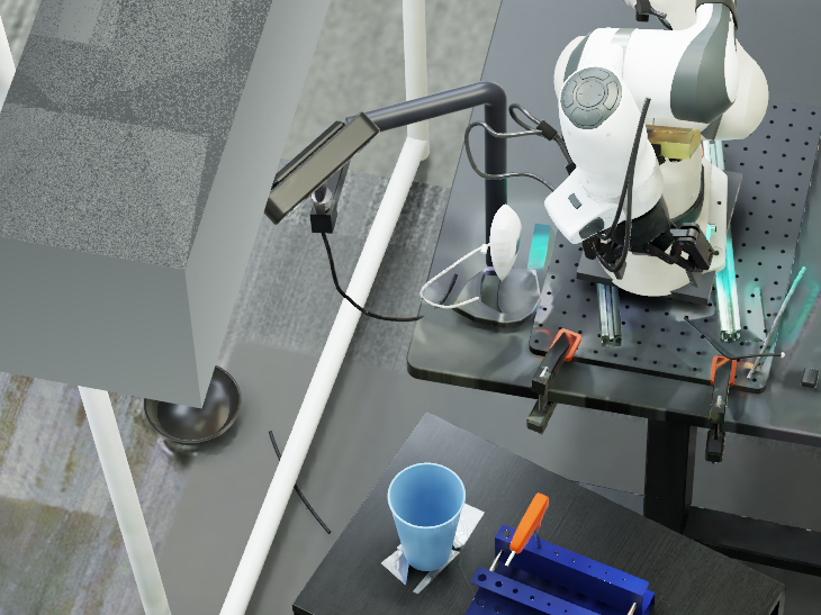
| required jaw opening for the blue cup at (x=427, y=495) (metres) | 0.08 |
